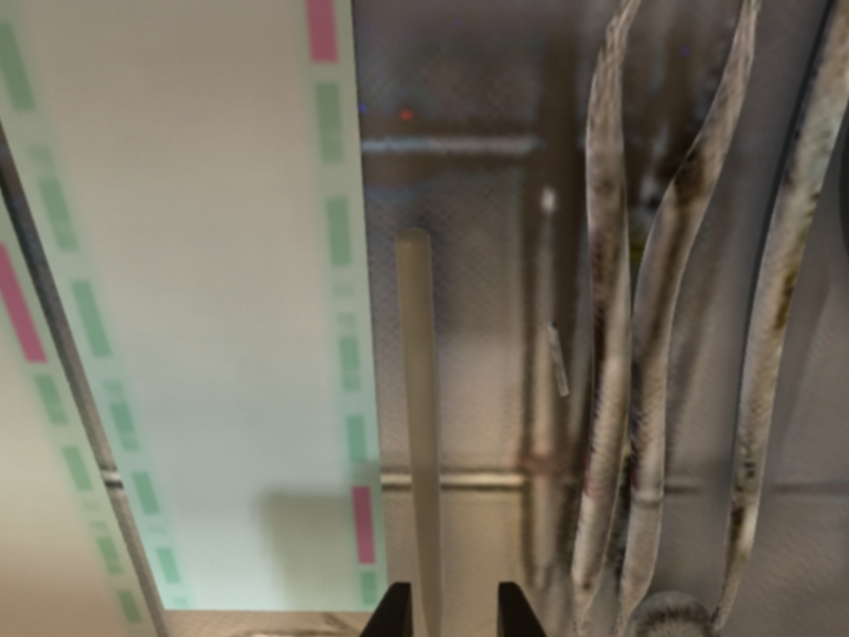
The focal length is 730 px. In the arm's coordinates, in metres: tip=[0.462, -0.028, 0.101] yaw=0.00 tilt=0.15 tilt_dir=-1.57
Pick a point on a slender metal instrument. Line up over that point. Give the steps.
Slender metal instrument: pixel (615, 357)
Spot straight below the gripper: (456, 491)
Gap right in the picture ~ 0.026 m
Gap up in the picture ~ 0.039 m
Picture right, in the arm's axes = (cos(yaw), sin(yaw)) = (cos(0.00), sin(0.00)) = (1.000, 0.000)
Picture up, in the arm's axes = (-sin(yaw), cos(yaw)) = (0.000, 1.000)
Move = gap right * picture right + gap up * picture up = 0.026 * (1.000, 0.000) + 0.039 * (0.000, 1.000) = (0.026, 0.039) m
Target = tip + move = (0.462, -0.028) + (0.026, 0.039) = (0.488, 0.011) m
Distance to move = sqrt(0.026**2 + 0.039**2) = 0.047 m
Already lined up (within 0.02 m)? 0.047 >= 0.02, so no
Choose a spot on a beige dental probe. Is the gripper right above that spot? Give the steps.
Beige dental probe: pixel (421, 289)
Spot straight below the gripper: (456, 491)
Gap right in the picture ~ -0.005 m
Gap up in the picture ~ 0.051 m
Picture right, in the arm's axes = (cos(yaw), sin(yaw)) = (cos(0.00), sin(0.00)) = (1.000, 0.000)
Picture up, in the arm's axes = (-sin(yaw), cos(yaw)) = (0.000, 1.000)
Move = gap right * picture right + gap up * picture up = -0.005 * (1.000, 0.000) + 0.051 * (0.000, 1.000) = (-0.005, 0.051) m
Target = tip + move = (0.462, -0.028) + (-0.005, 0.051) = (0.457, 0.023) m
Distance to move = sqrt((-0.005)**2 + 0.051**2) = 0.051 m
Lined up (within 0.02 m)? 0.051 >= 0.02, so no
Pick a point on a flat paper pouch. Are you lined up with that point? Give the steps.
Flat paper pouch: pixel (201, 124)
Spot straight below the gripper: (456, 491)
Gap right in the picture ~ -0.034 m
Gap up in the picture ~ 0.076 m
Picture right, in the arm's axes = (cos(yaw), sin(yaw)) = (cos(0.00), sin(0.00)) = (1.000, 0.000)
Picture up, in the arm's axes = (-sin(yaw), cos(yaw)) = (0.000, 1.000)
Move = gap right * picture right + gap up * picture up = -0.034 * (1.000, 0.000) + 0.076 * (0.000, 1.000) = (-0.034, 0.076) m
Target = tip + move = (0.462, -0.028) + (-0.034, 0.076) = (0.428, 0.048) m
Distance to move = sqrt((-0.034)**2 + 0.076**2) = 0.083 m
Lined up (within 0.02 m)? 0.083 >= 0.02, so no
